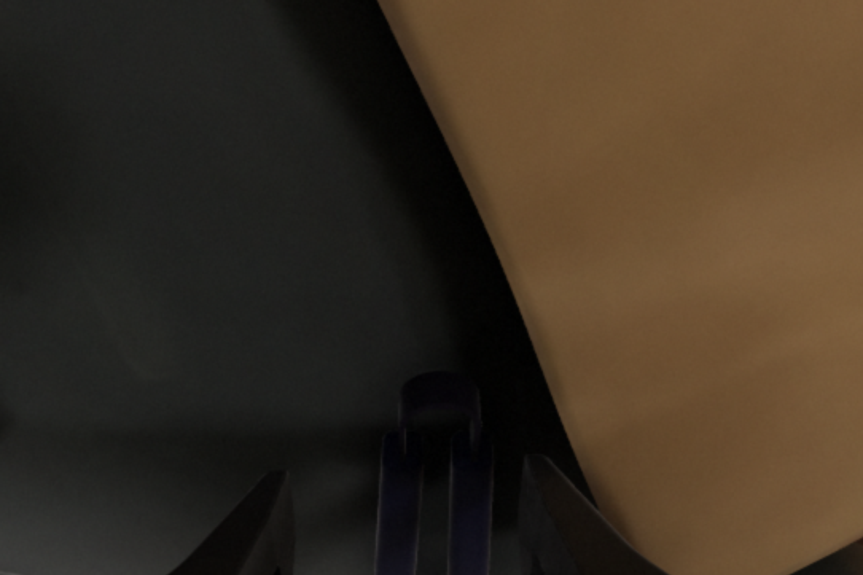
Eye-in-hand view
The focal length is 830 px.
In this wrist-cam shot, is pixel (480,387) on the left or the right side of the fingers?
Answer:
right
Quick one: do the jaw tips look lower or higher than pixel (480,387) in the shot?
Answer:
lower
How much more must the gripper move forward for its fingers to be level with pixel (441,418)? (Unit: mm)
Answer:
about 14 mm
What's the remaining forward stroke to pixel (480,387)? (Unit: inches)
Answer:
about 0.5 in
